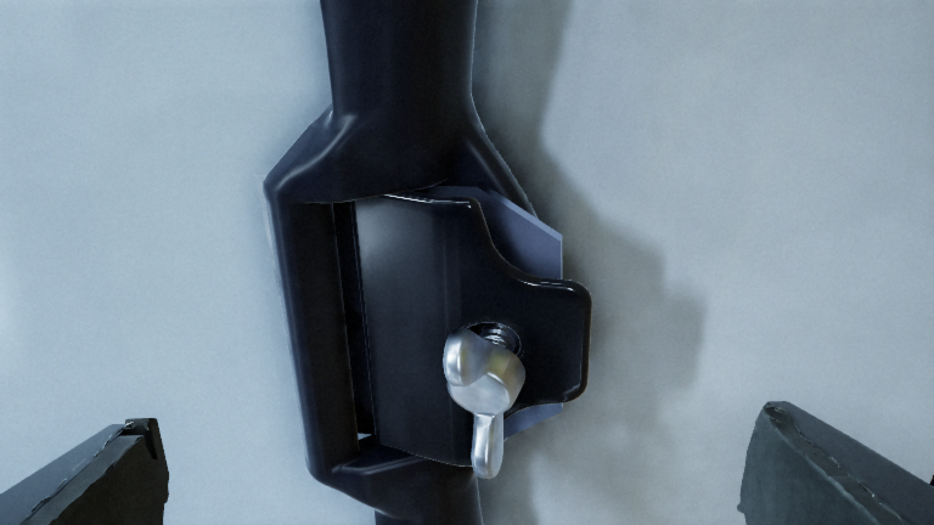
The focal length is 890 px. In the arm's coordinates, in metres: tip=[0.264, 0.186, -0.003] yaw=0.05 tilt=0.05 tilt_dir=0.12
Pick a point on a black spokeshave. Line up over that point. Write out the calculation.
Black spokeshave: at (411, 193)
Where the gripper would land: (443, 336)
Gap right in the picture ≈ -0.003 m
Gap up in the picture ≈ 0.021 m
Picture right, in the arm's axes = (cos(yaw), sin(yaw)) = (cos(0.05), sin(0.05)) = (0.999, 0.050)
Picture up, in the arm's axes = (-sin(yaw), cos(yaw)) = (-0.050, 0.999)
Move = gap right * picture right + gap up * picture up = -0.003 * (0.999, 0.050) + 0.021 * (-0.050, 0.999) = (-0.004, 0.021) m
New position = tip + move = (0.264, 0.186) + (-0.004, 0.021) = (0.260, 0.207) m
Length of the move = sqrt((-0.004)^2 + 0.021^2) = 0.021 m
Lined up to begin with (within 0.02 m)? 0.021 >= 0.02, so no
